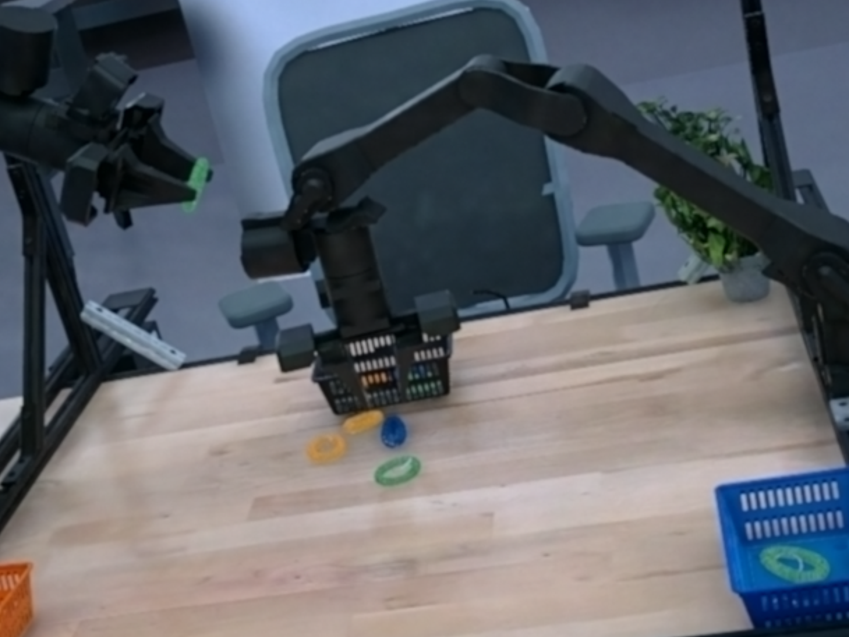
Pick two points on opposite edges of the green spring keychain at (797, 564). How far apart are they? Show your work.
True size ≈ 5.5 cm
Endpoints: (760, 555), (828, 572)
Size in pixels = √((828 - 760)² + (572 - 555)²) = 70 px
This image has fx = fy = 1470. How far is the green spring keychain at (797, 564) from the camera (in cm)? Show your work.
Depth = focal length × true size / size in pixels = 1470 × 5.5 / 70 = 115.5 cm
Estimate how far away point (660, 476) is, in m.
1.330
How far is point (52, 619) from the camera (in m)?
1.359
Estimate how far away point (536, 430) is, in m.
1.473
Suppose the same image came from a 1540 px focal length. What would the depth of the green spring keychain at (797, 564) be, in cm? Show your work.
Depth = focal length × true size / size in pixels = 1540 × 5.5 / 70 = 121.0 cm
